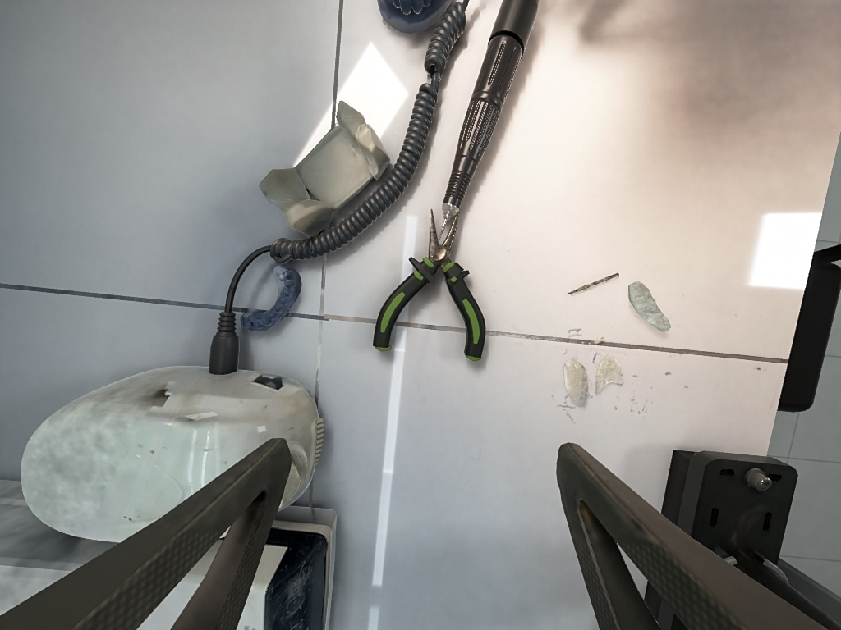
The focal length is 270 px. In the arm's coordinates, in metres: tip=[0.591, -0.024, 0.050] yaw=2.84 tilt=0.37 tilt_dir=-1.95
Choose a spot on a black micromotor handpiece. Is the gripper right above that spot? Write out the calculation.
Black micromotor handpiece: pixel (492, 102)
Spot straight below the gripper: (420, 361)
Gap right in the image ≈ 0.045 m
Gap up in the image ≈ 0.178 m
Image right, in the arm's axes = (cos(yaw), sin(yaw)) = (cos(2.84), sin(2.84)) = (-0.955, 0.297)
Image up, in the arm's axes = (-sin(yaw), cos(yaw)) = (-0.297, -0.955)
Move = gap right * image right + gap up * image up = 0.045 * (-0.955, 0.297) + 0.178 * (-0.297, -0.955) = (-0.096, -0.157) m
Target = tip + move = (0.591, -0.024) + (-0.096, -0.157) = (0.495, -0.181) m
Distance to move = sqrt((-0.096)^2 + (-0.157)^2) = 0.184 m
Lined up (within 0.02 m)? 0.184 >= 0.02, so no
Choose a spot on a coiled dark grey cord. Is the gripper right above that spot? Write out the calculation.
Coiled dark grey cord: pixel (421, 114)
Spot straight below the gripper: (420, 361)
Gap right in the image ≈ -0.001 m
Gap up in the image ≈ 0.176 m
Image right, in the arm's axes = (cos(yaw), sin(yaw)) = (cos(2.84), sin(2.84)) = (-0.955, 0.297)
Image up, in the arm's axes = (-sin(yaw), cos(yaw)) = (-0.297, -0.955)
Move = gap right * image right + gap up * image up = -0.001 * (-0.955, 0.297) + 0.176 * (-0.297, -0.955) = (-0.051, -0.168) m
Target = tip + move = (0.591, -0.024) + (-0.051, -0.168) = (0.540, -0.192) m
Distance to move = sqrt((-0.051)^2 + (-0.168)^2) = 0.176 m
Lined up (within 0.02 m)? 0.176 >= 0.02, so no
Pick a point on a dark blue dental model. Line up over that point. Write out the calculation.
Dark blue dental model: pixel (293, 282)
Spot straight below the gripper: (420, 361)
Gap right in the image ≈ -0.093 m
Gap up in the image ≈ 0.061 m
Image right, in the arm's axes = (cos(yaw), sin(yaw)) = (cos(2.84), sin(2.84)) = (-0.955, 0.297)
Image up, in the arm's axes = (-sin(yaw), cos(yaw)) = (-0.297, -0.955)
Move = gap right * image right + gap up * image up = -0.093 * (-0.955, 0.297) + 0.061 * (-0.297, -0.955) = (0.071, -0.086) m
Target = tip + move = (0.591, -0.024) + (0.071, -0.086) = (0.662, -0.110) m
Distance to move = sqrt(0.071^2 + (-0.086)^2) = 0.112 m
Lined up to begin with (within 0.02 m)? 0.112 >= 0.02, so no
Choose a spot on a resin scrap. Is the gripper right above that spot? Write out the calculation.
Resin scrap: pixel (608, 364)
Spot straight below the gripper: (420, 361)
Gap right in the image ≈ 0.149 m
Gap up in the image ≈ -0.001 m
Image right, in the arm's axes = (cos(yaw), sin(yaw)) = (cos(2.84), sin(2.84)) = (-0.955, 0.297)
Image up, in the arm's axes = (-sin(yaw), cos(yaw)) = (-0.297, -0.955)
Move = gap right * image right + gap up * image up = 0.149 * (-0.955, 0.297) + (-0.001) * (-0.297, -0.955) = (-0.142, 0.045) m
Target = tip + move = (0.591, -0.024) + (-0.142, 0.045) = (0.449, 0.021) m
Distance to move = sqrt((-0.142)^2 + 0.045^2) = 0.149 m
Lined up (within 0.02 m)? 0.149 >= 0.02, so no
